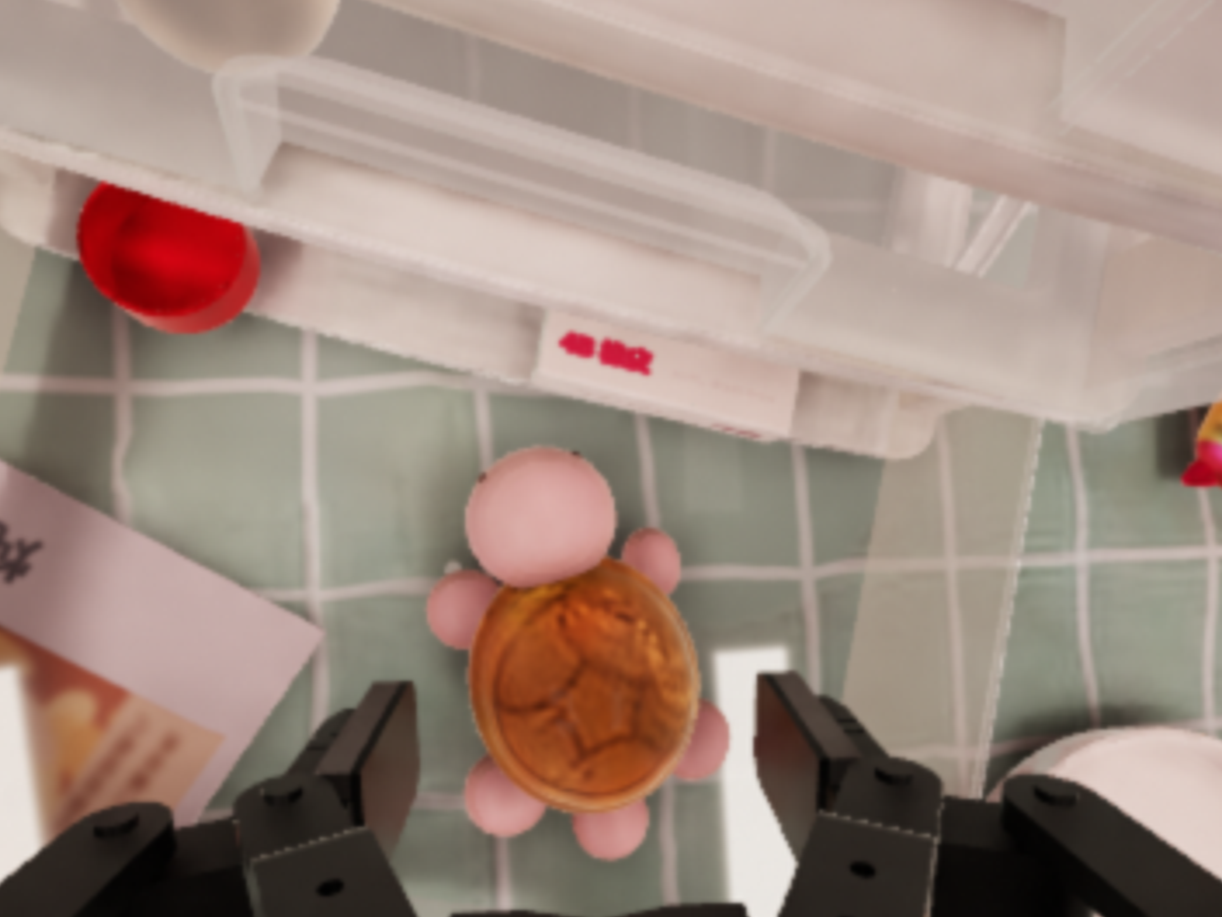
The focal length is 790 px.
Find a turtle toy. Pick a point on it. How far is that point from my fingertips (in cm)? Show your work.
Where the fingertips would meet: at (586, 729), depth ≈ 14.9 cm
Turtle toy: at (560, 706), depth ≈ 14.6 cm
Forward = object depth − fingertip depth = 14.6 − 14.9 = -0.3 cm
Right of the fingertips ≈ -0.5 cm
Down from the fingertips ≈ -0.4 cm
Distance = √(forward² + right² + down²) = √((-0.3)² + (-0.5)² + (-0.4)²) = 0.7 cm
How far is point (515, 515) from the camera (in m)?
0.150
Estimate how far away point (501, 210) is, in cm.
11.9
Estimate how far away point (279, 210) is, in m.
0.113
